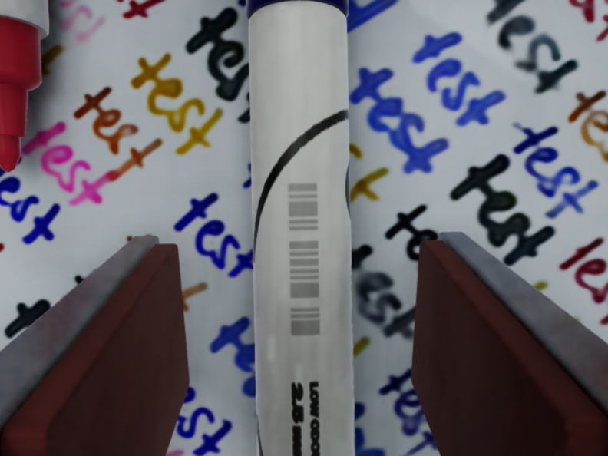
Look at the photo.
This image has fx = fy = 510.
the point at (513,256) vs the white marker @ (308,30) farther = The point at (513,256).
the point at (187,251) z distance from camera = 107 millimetres.
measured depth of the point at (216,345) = 108 millimetres.
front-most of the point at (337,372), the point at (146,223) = The point at (337,372).
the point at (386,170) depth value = 107 millimetres.
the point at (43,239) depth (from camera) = 106 millimetres.
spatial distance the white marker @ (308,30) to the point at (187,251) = 53 millimetres.
